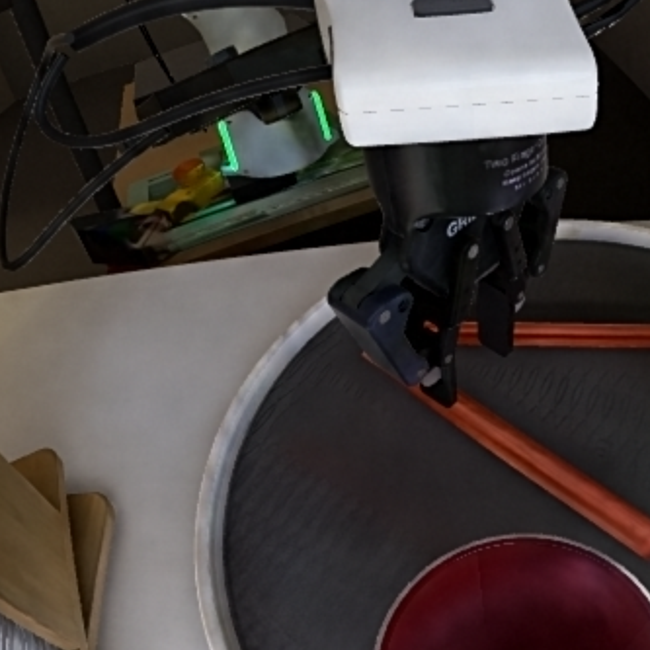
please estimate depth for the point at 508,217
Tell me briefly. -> 240 millimetres.
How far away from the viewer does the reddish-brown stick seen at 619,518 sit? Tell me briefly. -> Approximately 261 millimetres.
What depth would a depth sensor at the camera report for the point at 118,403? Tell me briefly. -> 436 millimetres from the camera.
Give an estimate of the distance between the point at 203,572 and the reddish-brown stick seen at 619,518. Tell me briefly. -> About 216 millimetres.
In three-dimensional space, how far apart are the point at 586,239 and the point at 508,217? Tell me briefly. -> Around 235 millimetres, point to point.
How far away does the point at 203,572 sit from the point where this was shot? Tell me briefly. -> Roughly 278 millimetres from the viewpoint.
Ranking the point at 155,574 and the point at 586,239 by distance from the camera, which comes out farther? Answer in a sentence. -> The point at 586,239 is the more distant one.
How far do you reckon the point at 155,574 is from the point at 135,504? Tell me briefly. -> About 57 millimetres apart.
